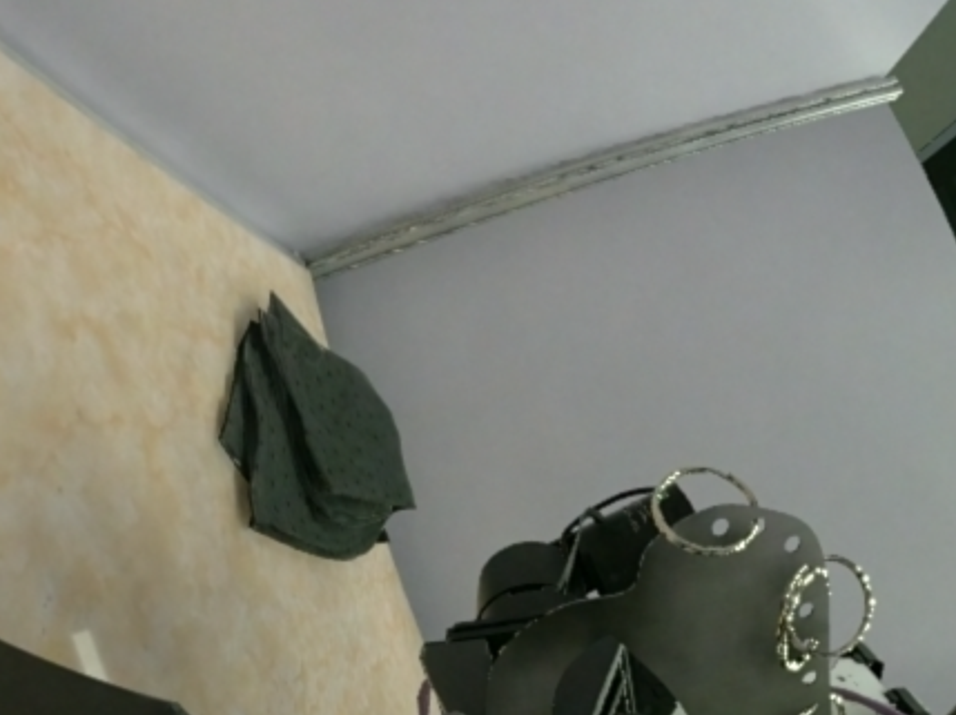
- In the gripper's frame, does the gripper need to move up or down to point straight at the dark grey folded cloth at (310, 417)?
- Down
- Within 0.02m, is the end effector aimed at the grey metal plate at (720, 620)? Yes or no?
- No
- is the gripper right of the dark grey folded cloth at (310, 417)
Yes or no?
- Yes
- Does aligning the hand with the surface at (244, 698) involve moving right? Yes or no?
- No
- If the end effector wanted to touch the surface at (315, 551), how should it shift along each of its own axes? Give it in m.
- Left: 0.187m, down: 0.206m and forward: 0.309m
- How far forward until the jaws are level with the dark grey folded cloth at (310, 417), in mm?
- About 359mm
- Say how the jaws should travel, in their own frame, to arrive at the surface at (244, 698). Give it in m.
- Left: 0.177m, down: 0.192m and forward: 0.129m
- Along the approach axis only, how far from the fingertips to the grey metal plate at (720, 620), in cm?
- About 0.8cm
